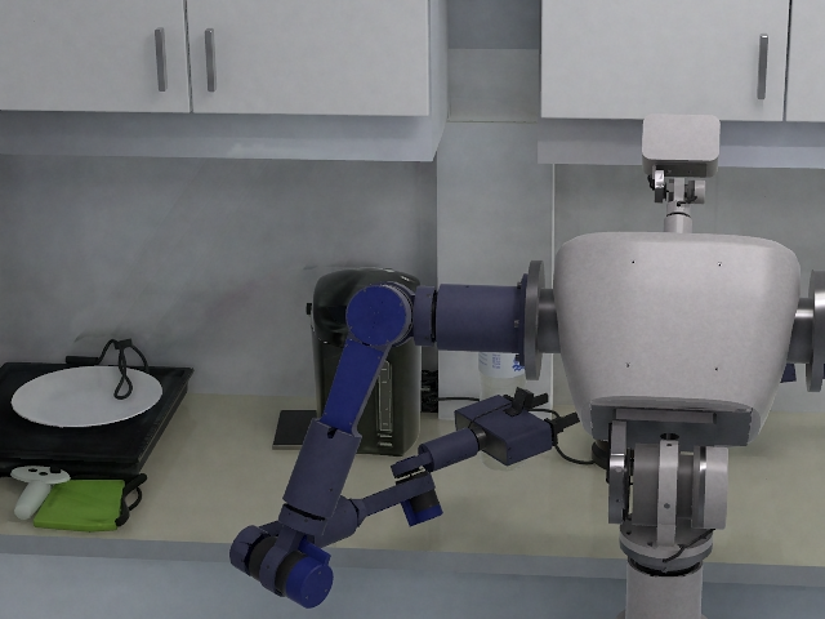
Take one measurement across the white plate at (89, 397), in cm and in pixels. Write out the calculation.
Real size ~ 27.1 cm
Opposite edges: (12, 397), (159, 397)
Size in pixels = 159 - 12 = 147 px
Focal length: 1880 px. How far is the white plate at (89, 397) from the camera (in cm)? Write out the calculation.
Depth = focal length * real size / size in pixels = 1880 * 27.1 / 147 = 346.6 cm
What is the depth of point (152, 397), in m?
3.461
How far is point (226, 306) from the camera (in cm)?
357.4
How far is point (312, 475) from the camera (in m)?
2.548
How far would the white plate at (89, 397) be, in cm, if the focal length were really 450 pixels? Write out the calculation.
Depth = focal length * real size / size in pixels = 450 * 27.1 / 147 = 83.0 cm
